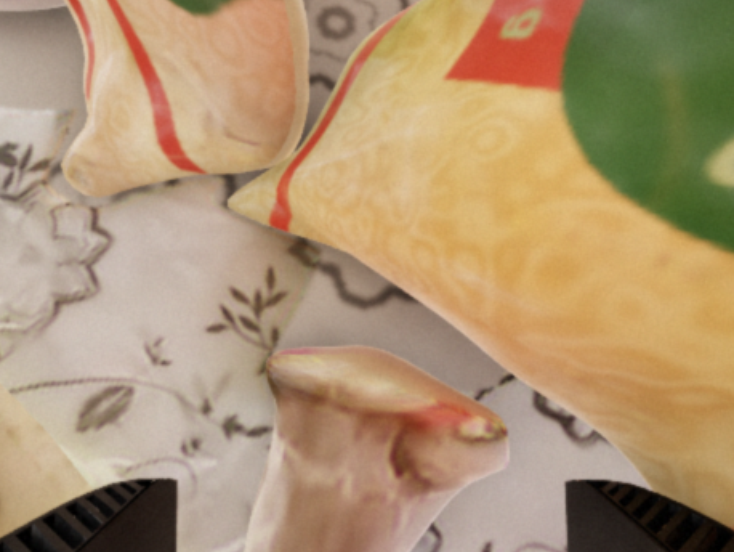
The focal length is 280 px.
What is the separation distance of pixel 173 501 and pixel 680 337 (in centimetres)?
11.0

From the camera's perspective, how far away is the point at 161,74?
90mm

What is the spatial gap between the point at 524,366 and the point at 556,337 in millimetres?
16

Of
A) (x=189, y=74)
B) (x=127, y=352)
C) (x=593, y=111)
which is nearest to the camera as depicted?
(x=593, y=111)

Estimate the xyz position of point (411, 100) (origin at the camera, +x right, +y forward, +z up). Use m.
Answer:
(0.012, 0.073, 0.048)

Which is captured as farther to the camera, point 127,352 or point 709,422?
point 127,352

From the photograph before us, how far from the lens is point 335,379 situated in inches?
3.46

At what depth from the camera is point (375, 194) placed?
0.258 feet

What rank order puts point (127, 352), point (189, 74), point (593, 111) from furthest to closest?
point (127, 352)
point (189, 74)
point (593, 111)

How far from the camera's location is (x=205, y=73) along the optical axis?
89 millimetres

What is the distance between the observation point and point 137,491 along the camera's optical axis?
61 millimetres

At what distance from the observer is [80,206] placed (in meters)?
0.11

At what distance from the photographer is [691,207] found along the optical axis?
0.04m

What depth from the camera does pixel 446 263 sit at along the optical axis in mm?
64

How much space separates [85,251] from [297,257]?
86 millimetres

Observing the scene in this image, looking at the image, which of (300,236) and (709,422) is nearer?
(709,422)

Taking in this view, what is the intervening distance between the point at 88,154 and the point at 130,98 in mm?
31

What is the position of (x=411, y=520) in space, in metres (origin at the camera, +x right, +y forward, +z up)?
(0.012, 0.080, -0.066)

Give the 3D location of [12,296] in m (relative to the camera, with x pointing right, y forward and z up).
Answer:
(-0.141, 0.108, -0.007)

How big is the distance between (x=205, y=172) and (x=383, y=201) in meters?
0.09

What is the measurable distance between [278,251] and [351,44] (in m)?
0.11

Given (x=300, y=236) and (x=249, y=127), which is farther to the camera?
(x=300, y=236)

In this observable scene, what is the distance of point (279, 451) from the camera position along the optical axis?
88 mm
